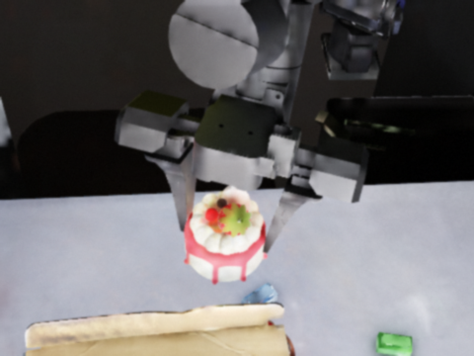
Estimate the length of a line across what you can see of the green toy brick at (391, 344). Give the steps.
Physical span ≈ 3.2 cm
Edge pixels: (376, 342), (411, 347)
Span in pixels = sqrt((411 - 376)^2 + (347 - 342)^2) = 35 px
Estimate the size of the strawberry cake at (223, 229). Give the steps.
Physical span ≈ 7.2 cm
Edge pixels: (221, 191), (227, 281)
Span in pixels = sqrt((227 - 221)^2 + (281 - 191)^2) = 90 px
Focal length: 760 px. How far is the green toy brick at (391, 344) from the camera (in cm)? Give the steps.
Distance = focal length * physical span / span in pixels = 760 * 3.2 / 35 = 69.5 cm
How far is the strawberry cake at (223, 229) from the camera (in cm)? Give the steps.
Distance = focal length * physical span / span in pixels = 760 * 7.2 / 90 = 60.8 cm
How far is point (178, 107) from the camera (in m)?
0.574
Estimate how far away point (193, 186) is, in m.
0.606
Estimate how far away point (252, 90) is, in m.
0.530
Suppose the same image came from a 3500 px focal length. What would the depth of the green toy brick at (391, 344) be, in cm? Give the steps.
Distance = focal length * physical span / span in pixels = 3500 * 3.2 / 35 = 320.0 cm
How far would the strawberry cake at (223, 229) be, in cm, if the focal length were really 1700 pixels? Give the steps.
Distance = focal length * physical span / span in pixels = 1700 * 7.2 / 90 = 136.0 cm
